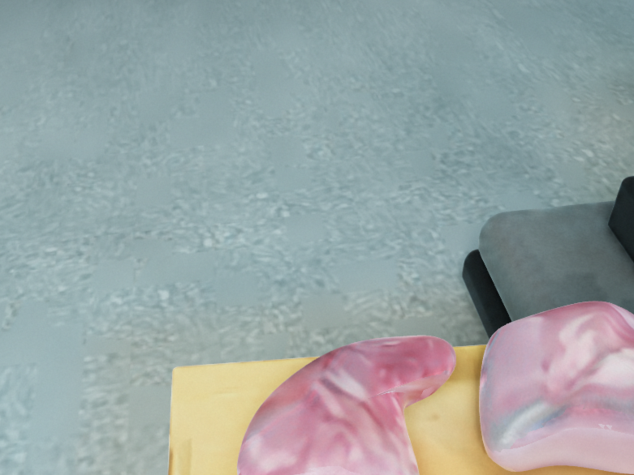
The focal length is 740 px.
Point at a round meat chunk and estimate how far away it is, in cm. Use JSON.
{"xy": [611, 365], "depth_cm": 42.7}
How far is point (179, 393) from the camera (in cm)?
48.8
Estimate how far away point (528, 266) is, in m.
0.953
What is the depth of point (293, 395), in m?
0.430
